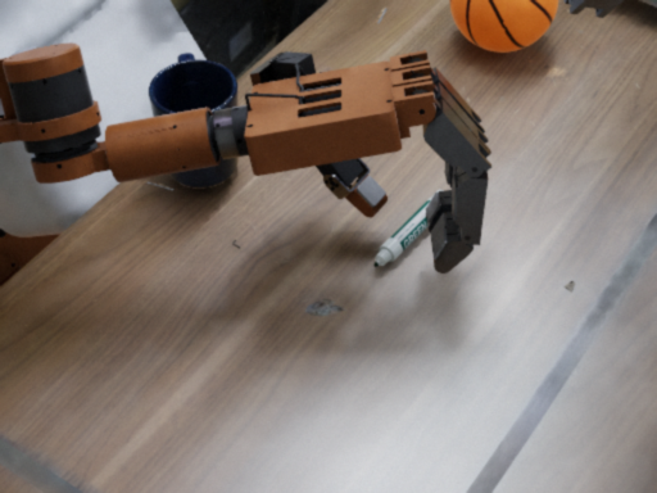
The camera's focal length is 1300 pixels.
Seen from the camera, the spot at pixel (x=277, y=84) lies at a depth of one hundred fourteen centimetres.
Straight-line distance, the green marker at (x=415, y=222) to the spot at pixel (x=75, y=167): thirty-three centimetres.
Measured from the camera, the green marker at (x=415, y=222) is one hundred twenty-three centimetres away.
The spot at pixel (x=172, y=378) is at a depth of one hundred thirteen centimetres.
From the lens, the spot at pixel (x=75, y=167) is about one hundred nine centimetres away.
Looking through the camera, the spot at pixel (x=279, y=249) is about one hundred twenty-four centimetres away.
